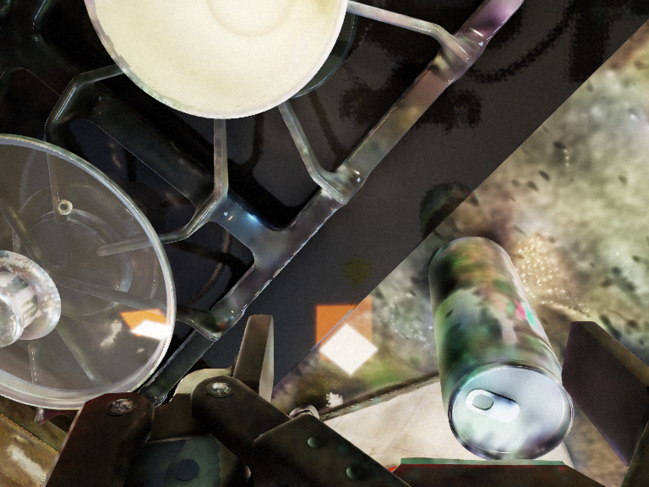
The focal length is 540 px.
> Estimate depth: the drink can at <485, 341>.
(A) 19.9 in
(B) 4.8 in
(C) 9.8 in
C
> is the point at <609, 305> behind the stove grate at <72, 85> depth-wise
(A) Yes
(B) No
A
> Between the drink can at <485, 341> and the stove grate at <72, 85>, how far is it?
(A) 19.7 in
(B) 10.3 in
B
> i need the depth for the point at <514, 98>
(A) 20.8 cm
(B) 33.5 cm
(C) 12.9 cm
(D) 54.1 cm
B
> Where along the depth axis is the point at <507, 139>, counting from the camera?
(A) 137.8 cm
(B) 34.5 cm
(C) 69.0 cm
B
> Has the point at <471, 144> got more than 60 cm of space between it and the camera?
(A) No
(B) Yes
A
